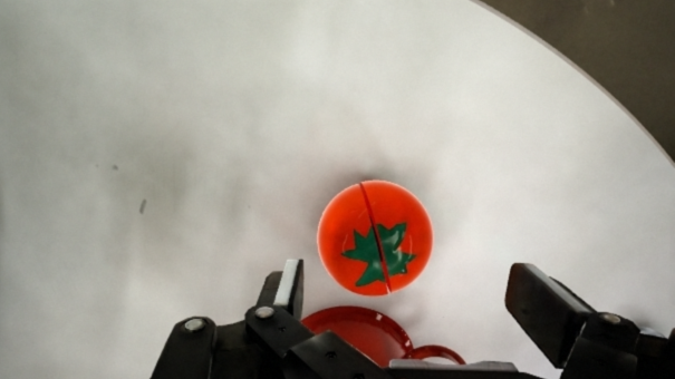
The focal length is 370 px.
**Question:** Need to align with the red tomato timer: what's my horizontal and vertical correction in cm?
**Answer:** 0.0 to the left and 1.1 up

**Question:** I'm the arm. In my wrist camera, how far is the point at <353, 68> above or below where I'm pointing in cm?
**Answer:** 8.5 up

**Question:** The point at <353, 312>: offset from the fingertips, in the hand frame in cm?
**Answer:** 1.6 to the left, 5.6 down and 4.9 forward

**Question:** Would the point at <353, 68> remain out ahead of the end effector after it moves 11 cm forward? Answer yes or no.
**Answer:** no

